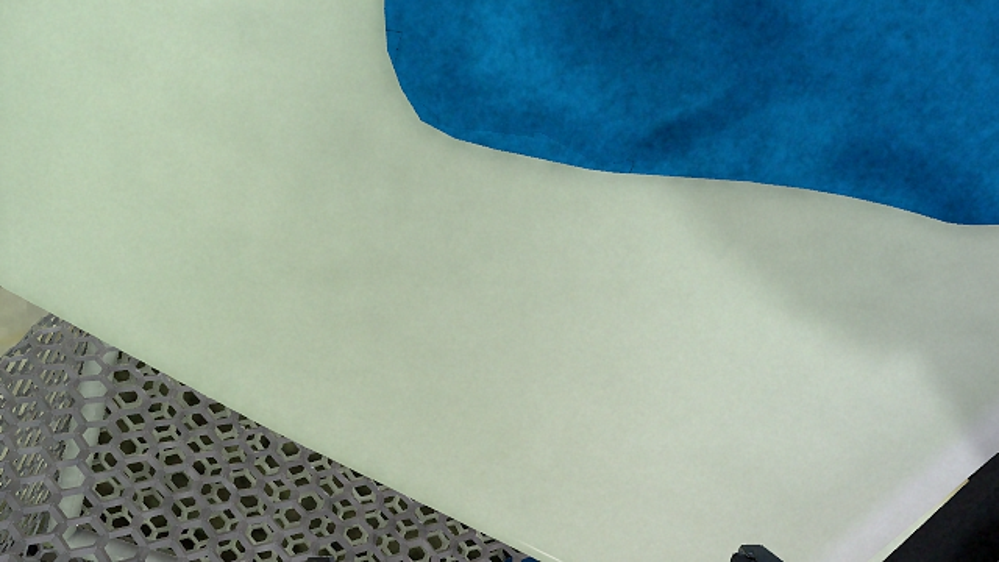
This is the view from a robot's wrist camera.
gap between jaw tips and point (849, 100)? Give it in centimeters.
15.6
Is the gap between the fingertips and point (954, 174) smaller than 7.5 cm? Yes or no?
no
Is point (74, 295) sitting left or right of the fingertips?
left
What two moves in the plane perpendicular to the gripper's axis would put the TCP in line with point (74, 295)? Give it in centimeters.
12.2 left, 2.4 down
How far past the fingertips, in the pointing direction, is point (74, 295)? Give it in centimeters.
12.8
